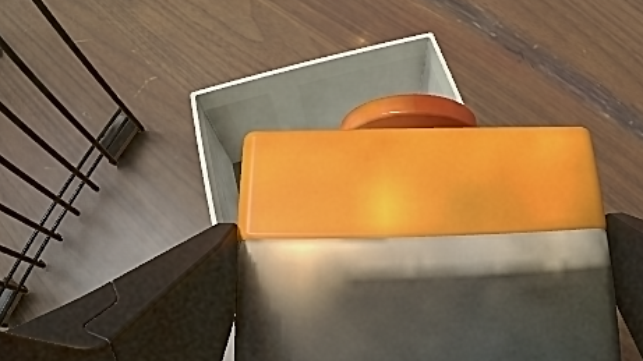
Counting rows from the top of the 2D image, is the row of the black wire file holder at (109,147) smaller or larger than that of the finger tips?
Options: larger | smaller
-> smaller
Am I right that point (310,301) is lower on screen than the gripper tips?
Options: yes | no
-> yes
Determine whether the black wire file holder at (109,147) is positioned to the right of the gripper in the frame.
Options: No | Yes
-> No
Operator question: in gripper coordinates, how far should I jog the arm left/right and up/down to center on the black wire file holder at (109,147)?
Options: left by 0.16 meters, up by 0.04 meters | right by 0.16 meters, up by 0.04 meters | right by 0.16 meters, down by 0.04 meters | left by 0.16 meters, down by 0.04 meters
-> left by 0.16 meters, down by 0.04 meters
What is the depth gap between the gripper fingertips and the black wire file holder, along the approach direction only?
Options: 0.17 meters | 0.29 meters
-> 0.17 meters
